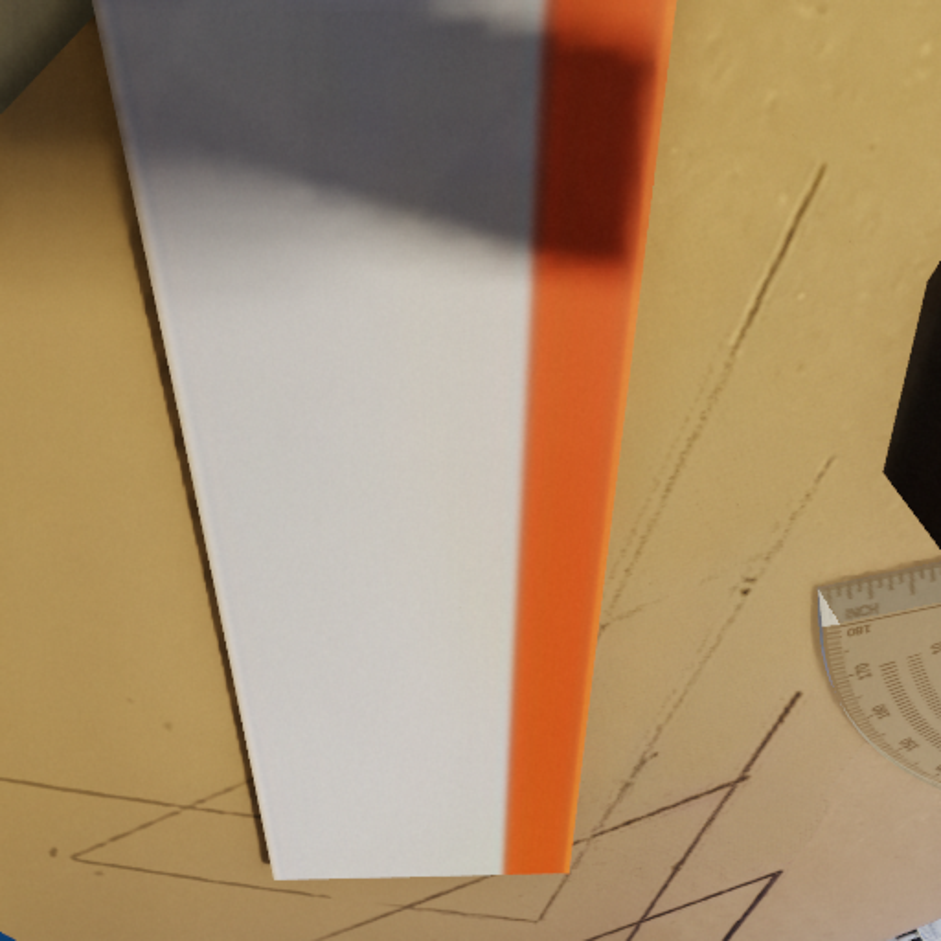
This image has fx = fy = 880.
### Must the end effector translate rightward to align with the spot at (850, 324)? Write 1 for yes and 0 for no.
1

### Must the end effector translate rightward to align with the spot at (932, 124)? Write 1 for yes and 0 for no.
1

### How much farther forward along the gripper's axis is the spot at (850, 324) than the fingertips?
Around 3.6cm to go.

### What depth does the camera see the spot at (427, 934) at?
19.4cm, roughly.

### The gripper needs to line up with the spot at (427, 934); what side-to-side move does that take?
0.6cm to the left to line up with the spot at (427, 934).

